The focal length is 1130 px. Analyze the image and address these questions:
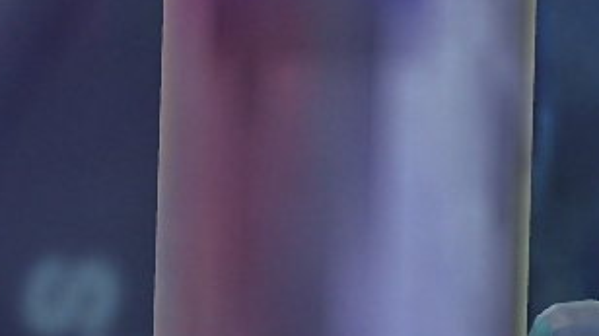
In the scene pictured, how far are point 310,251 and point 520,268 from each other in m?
0.017

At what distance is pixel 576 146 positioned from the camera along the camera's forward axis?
0.489ft

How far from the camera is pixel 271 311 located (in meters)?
0.072

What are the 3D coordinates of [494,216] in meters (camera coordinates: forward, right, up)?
(0.076, 0.013, -0.003)

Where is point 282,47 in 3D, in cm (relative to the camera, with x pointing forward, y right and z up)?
(7.4, -0.1, 0.8)

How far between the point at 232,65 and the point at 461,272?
0.067 ft

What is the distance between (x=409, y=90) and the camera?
7.3cm

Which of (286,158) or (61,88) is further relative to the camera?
(61,88)

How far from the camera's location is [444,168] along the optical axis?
74 mm

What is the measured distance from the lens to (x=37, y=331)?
5.88 inches

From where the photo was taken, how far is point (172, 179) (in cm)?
8.0

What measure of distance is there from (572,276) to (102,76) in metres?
0.068

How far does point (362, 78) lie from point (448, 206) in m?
0.010

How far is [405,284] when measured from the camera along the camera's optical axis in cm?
7.2

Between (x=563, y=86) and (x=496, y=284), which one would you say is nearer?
(x=496, y=284)

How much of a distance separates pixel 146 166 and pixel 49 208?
1.4 cm

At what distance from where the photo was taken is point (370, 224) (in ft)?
0.237

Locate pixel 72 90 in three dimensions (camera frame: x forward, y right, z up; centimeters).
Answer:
(15.2, -3.1, 1.1)

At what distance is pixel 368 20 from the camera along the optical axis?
0.073 m

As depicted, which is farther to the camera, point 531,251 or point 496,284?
point 531,251
